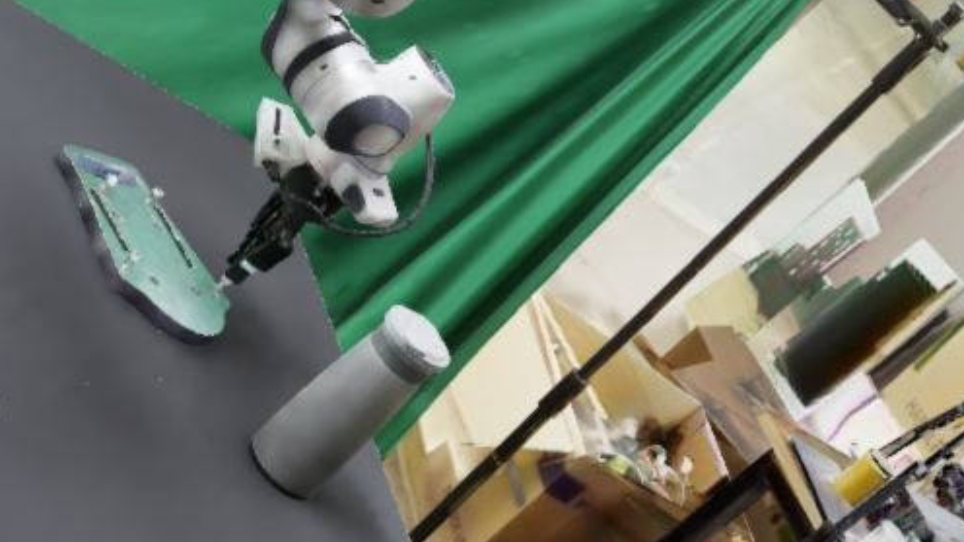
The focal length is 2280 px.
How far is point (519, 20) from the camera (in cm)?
301.5
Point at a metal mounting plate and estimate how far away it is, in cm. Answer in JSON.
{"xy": [179, 276], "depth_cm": 264.5}
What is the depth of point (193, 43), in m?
3.027
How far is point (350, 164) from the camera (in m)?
2.566
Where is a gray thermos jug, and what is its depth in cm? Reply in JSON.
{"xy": [294, 443], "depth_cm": 251.1}
